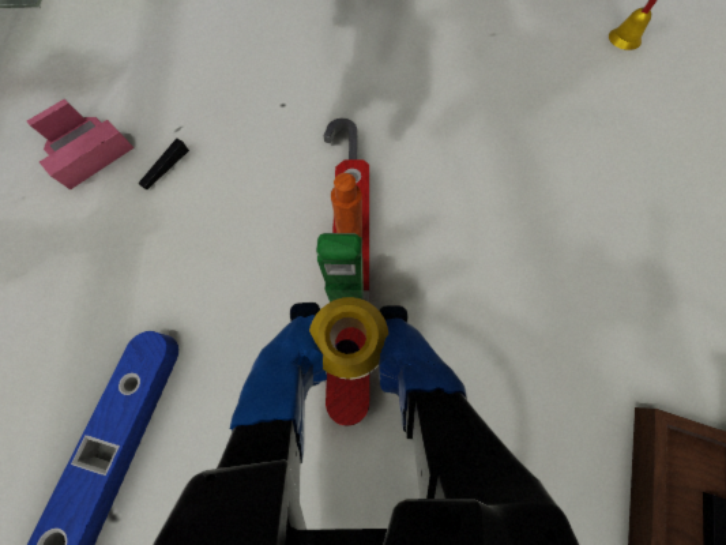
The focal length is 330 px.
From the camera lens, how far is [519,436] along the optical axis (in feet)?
0.606

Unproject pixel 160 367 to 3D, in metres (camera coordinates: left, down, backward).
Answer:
(0.114, 0.054, -0.186)

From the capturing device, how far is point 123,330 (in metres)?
0.207

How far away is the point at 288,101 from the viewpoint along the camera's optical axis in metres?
0.272

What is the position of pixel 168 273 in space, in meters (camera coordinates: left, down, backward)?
(0.130, 0.001, -0.220)

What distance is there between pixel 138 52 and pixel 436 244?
0.313 metres

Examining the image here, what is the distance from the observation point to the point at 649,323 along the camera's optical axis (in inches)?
8.12

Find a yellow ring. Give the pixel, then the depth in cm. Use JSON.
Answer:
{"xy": [352, 312], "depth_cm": 10.6}

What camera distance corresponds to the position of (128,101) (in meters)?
0.273

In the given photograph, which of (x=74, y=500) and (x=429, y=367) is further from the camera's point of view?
(x=74, y=500)

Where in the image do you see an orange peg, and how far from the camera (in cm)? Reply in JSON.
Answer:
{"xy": [352, 207], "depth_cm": 15.6}

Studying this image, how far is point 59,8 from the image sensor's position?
1.028 ft

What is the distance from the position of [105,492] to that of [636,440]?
0.283 m

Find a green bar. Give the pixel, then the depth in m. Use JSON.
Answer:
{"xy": [334, 269], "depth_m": 0.131}

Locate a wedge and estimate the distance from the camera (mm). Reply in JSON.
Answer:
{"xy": [160, 169], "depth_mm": 241}

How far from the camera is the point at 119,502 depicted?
0.576 feet

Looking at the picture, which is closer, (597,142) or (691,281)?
(691,281)

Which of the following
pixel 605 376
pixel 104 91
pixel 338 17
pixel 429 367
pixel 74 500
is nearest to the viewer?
pixel 429 367

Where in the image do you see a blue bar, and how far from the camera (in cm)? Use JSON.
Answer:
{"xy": [130, 393], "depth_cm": 18.1}

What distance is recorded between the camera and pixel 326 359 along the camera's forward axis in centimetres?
10.1

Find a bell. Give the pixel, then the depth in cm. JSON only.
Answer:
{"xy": [625, 41], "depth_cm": 28.6}

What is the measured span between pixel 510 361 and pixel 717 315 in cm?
13.8

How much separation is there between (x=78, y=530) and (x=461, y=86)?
1.233 ft
